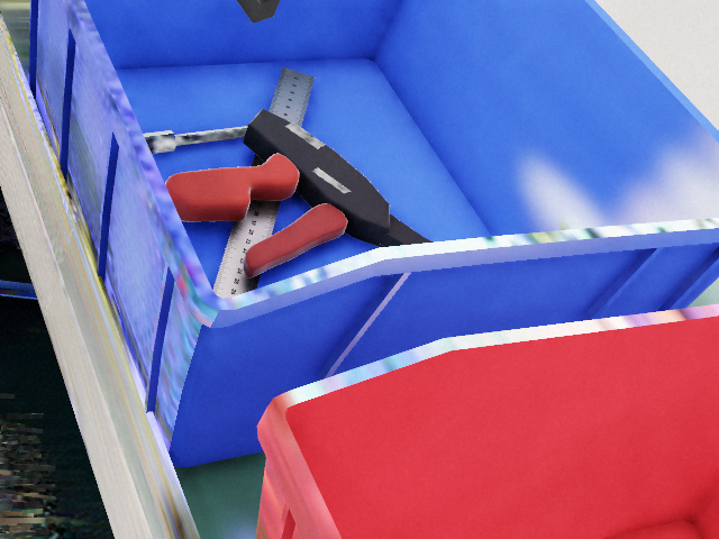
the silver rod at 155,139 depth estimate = 36 in.
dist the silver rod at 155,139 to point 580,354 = 16 in.
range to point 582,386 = 26 in.
